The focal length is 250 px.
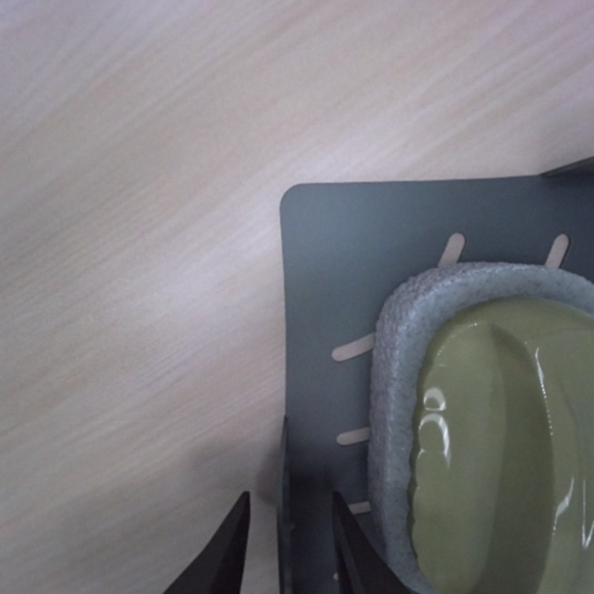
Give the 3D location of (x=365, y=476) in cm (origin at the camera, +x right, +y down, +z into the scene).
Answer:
(3.2, 8.5, 11.8)

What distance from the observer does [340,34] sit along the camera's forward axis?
0.291 ft

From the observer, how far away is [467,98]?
0.092 meters

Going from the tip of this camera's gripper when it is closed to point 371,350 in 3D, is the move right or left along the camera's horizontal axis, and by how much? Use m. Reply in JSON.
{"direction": "right", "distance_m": 0.035}

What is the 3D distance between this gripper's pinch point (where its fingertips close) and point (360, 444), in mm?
40

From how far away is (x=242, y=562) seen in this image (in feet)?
0.315

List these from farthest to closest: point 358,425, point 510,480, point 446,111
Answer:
1. point 358,425
2. point 446,111
3. point 510,480

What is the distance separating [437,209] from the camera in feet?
0.320

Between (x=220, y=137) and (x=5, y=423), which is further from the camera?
(x=5, y=423)

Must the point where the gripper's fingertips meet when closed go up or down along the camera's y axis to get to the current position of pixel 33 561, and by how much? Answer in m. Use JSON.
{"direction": "down", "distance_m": 0.043}

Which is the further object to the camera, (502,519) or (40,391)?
(40,391)

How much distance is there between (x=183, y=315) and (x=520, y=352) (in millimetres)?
114

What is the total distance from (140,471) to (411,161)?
18.1cm

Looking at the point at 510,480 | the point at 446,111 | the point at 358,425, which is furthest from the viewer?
the point at 358,425

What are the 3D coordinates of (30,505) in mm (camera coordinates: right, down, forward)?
(-130, 102, 122)

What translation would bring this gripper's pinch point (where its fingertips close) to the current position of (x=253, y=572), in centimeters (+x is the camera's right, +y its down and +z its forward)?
(-2.0, 5.0, 1.7)

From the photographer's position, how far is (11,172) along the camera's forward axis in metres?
0.096

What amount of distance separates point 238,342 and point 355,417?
0.063 metres

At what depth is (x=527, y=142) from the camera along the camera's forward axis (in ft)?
0.312

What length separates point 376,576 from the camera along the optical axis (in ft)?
0.224

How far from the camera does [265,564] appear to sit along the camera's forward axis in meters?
0.129

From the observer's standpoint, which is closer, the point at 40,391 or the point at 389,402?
the point at 389,402

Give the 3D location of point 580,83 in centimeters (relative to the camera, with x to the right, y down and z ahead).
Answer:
(10.4, -7.8, 9.2)

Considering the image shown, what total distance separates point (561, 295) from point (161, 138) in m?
0.148

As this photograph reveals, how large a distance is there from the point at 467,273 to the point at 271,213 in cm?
7.2

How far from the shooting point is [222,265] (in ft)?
0.336
